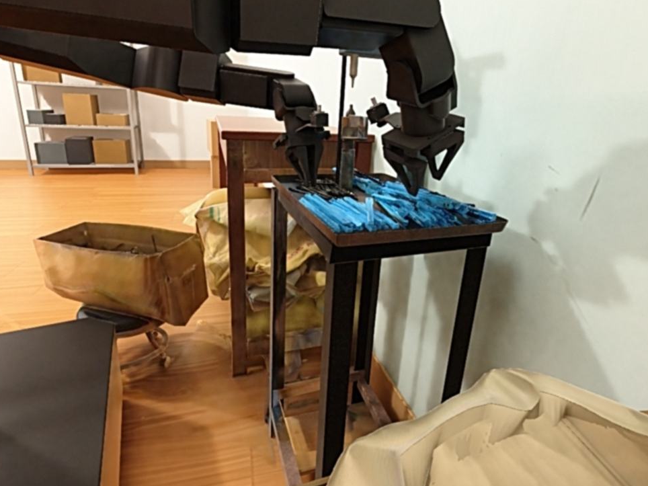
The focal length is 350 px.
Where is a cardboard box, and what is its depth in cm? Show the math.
Position in the image: (111, 278)
Opposite edges: (114, 309), (127, 223)
Size in the image = √((127 − 114)² + (309 − 223)²) = 87 px
Real size ≈ 27.0 cm
Depth = focal length × real size / size in the image = 350 × 27.0 / 87 = 108.6 cm
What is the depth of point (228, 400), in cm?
103.2
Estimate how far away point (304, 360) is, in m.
1.21
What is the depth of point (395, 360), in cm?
96.9
